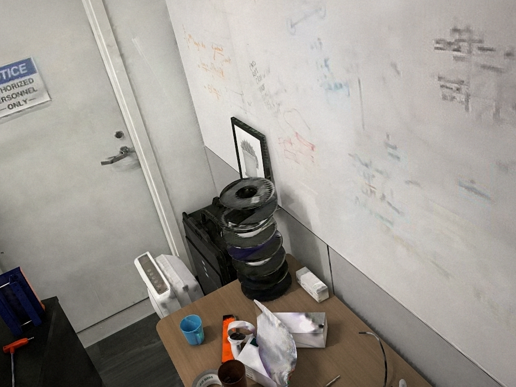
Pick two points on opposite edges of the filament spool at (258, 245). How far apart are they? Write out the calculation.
True size ≈ 20.0 cm
Edge pixels: (230, 255), (282, 238)
Size in the image = √((282 - 230)² + (255 - 238)²) = 55 px
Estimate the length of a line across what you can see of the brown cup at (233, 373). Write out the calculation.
True size ≈ 8.6 cm
Edge pixels: (217, 373), (245, 373)
Size in the image = 245 - 217 = 28 px
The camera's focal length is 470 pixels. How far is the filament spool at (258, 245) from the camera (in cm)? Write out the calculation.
Distance = focal length × true size / size in the image = 470 × 20.0 / 55 = 170.9 cm
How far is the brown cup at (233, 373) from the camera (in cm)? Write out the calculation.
Distance = focal length × true size / size in the image = 470 × 8.6 / 28 = 144.4 cm
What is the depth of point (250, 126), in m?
1.843
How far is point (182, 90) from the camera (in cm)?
236.8
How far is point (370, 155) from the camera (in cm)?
120.1
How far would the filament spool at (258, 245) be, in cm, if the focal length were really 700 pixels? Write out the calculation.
Distance = focal length × true size / size in the image = 700 × 20.0 / 55 = 254.5 cm
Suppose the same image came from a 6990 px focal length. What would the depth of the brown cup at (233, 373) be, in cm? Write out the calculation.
Distance = focal length × true size / size in the image = 6990 × 8.6 / 28 = 2146.9 cm
